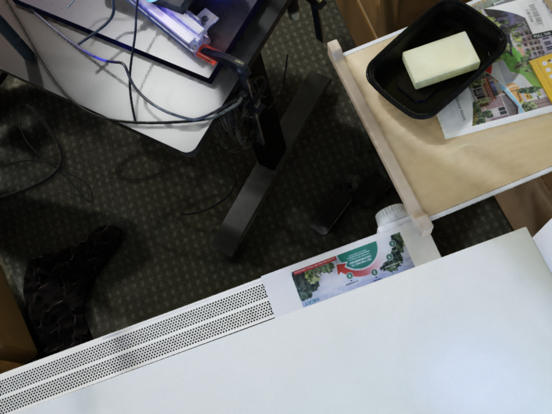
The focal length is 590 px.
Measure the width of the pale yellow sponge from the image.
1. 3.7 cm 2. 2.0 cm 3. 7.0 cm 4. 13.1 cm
3
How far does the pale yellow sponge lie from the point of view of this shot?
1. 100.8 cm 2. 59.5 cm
1
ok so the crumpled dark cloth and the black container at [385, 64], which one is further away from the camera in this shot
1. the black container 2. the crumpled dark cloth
2
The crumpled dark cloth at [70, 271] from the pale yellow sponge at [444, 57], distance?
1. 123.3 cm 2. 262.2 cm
1
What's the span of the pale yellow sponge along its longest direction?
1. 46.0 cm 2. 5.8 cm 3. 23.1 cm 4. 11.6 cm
4
